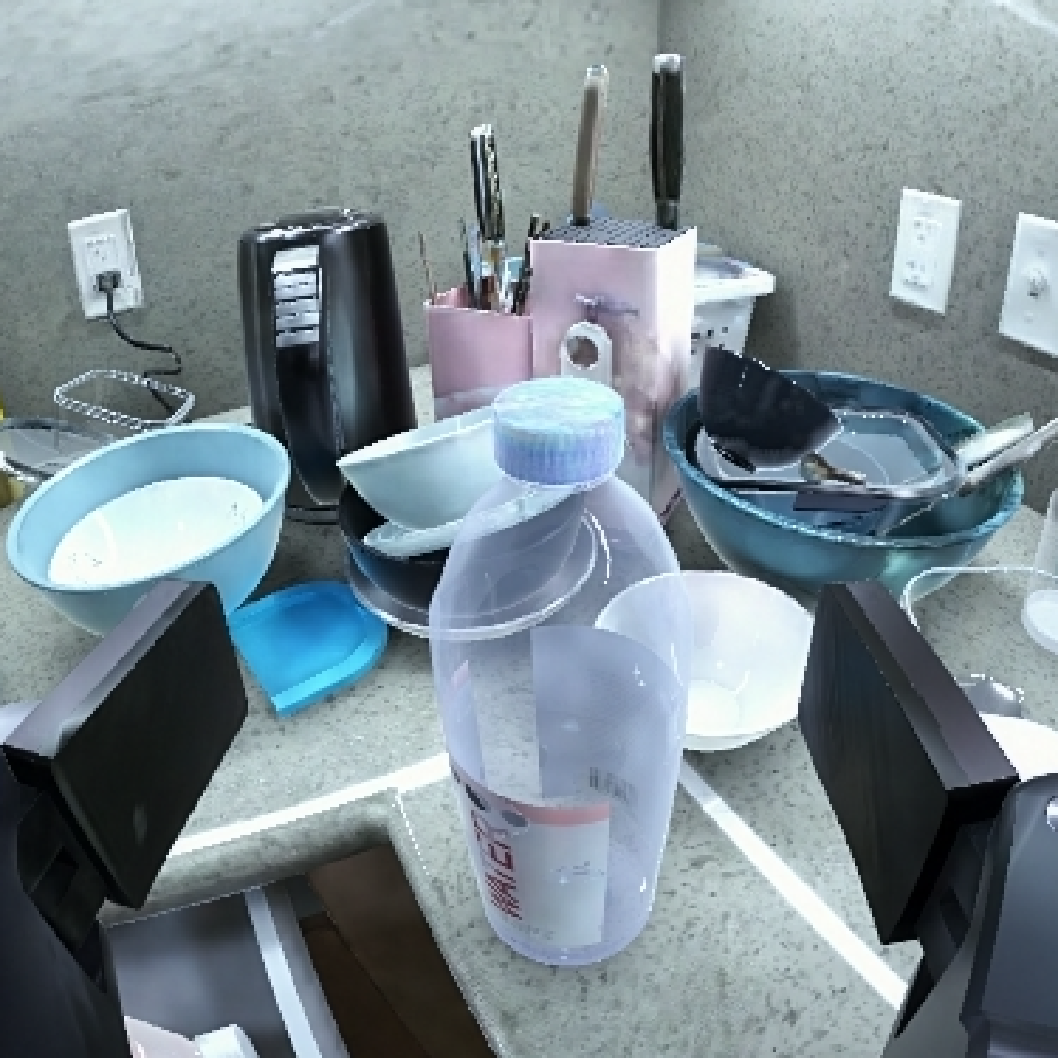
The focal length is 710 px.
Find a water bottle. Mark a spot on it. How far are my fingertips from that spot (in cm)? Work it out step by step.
Where the fingertips would meet: pixel (517, 618), depth ≈ 9.2 cm
Water bottle: pixel (537, 734), depth ≈ 17.7 cm
Ahead = object depth − fingertip depth = 17.7 − 9.2 = 8.5 cm
Right of the fingertips ≈ -0.3 cm
Down from the fingertips ≈ 5.1 cm
Total distance = √(ahead² + right² + down²) = √(8.5² + (-0.3)² + 5.1²) = 9.9 cm
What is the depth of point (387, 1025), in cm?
51.6
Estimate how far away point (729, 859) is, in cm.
31.0
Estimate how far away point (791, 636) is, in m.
0.39
